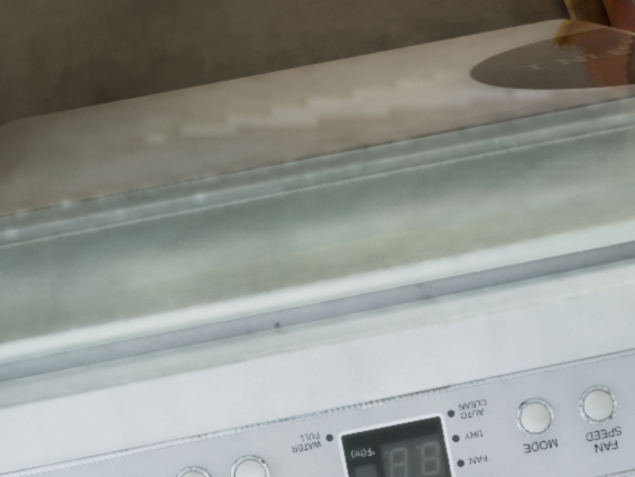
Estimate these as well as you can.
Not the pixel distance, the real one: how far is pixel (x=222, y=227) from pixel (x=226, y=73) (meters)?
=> Approx. 0.695 m
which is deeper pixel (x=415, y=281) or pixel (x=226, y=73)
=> Pixel (x=226, y=73)
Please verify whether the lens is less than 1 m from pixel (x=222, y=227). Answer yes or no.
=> Yes
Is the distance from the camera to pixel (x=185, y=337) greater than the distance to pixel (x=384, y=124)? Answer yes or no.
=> No
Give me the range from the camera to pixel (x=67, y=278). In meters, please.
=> Approx. 0.598 m
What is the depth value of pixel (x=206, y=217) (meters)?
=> Approx. 0.643 m
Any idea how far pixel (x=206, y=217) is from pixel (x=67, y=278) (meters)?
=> Approx. 0.078 m
